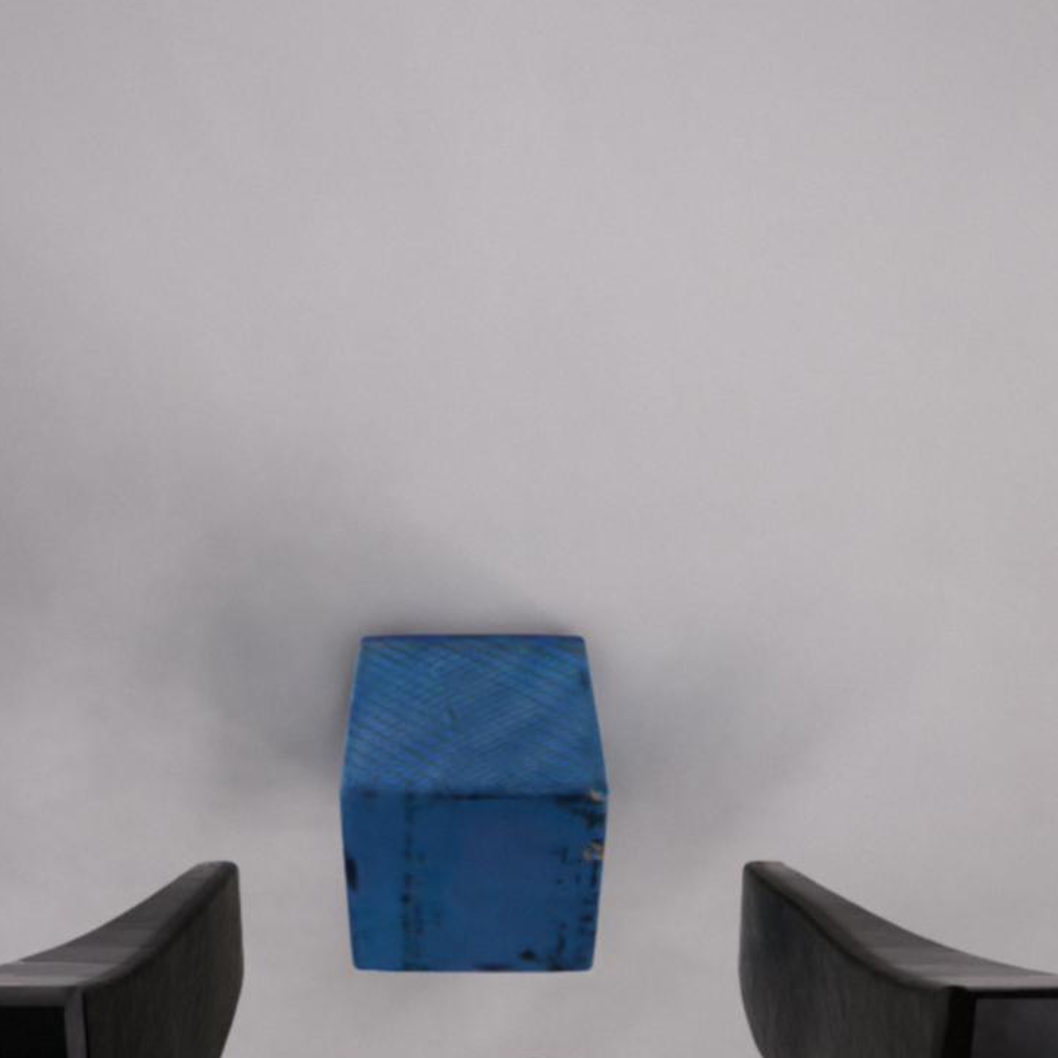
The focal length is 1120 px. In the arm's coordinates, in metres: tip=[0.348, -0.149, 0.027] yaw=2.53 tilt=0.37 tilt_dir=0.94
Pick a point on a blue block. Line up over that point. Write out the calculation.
Blue block: at (489, 851)
Spot straight below the gripper: (486, 811)
Error right in the picture ≈ 0.000 m
Error up in the picture ≈ -0.009 m
Picture right, in the arm's axes = (cos(yaw), sin(yaw)) = (cos(2.53), sin(2.53)) = (-0.819, 0.574)
Picture up, in the arm's axes = (-sin(yaw), cos(yaw)) = (-0.574, -0.819)
Move = error right · picture right + error up · picture up = 0.000 · (-0.819, 0.574) + (-0.009) · (-0.574, -0.819) = (0.005, 0.007) m
Goal = tip + move = (0.348, -0.149) + (0.005, 0.007) = (0.353, -0.142) m
Distance to move = √(0.005² + 0.007²) = 0.009 m
Already lined up (within 0.02 m)? 0.009 < 0.02, so yes
